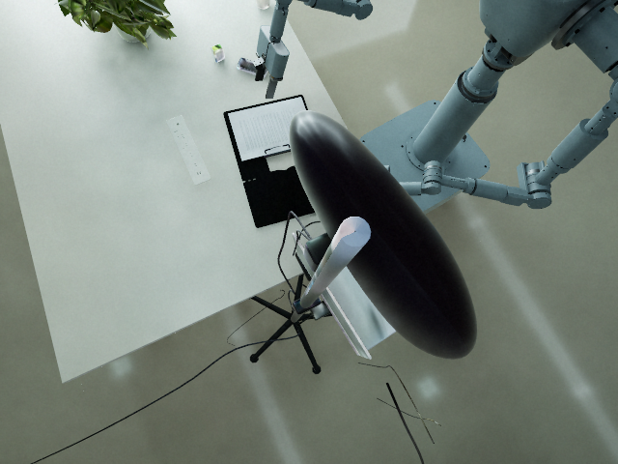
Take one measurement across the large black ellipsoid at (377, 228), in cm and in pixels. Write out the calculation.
Physical size ≈ 47.9 cm
Edges: (298, 113), (465, 355)
Size in pixels = √((465 - 298)² + (355 - 113)²) = 294 px
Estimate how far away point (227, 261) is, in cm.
131.8
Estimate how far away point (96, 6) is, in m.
1.353
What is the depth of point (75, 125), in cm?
143.6
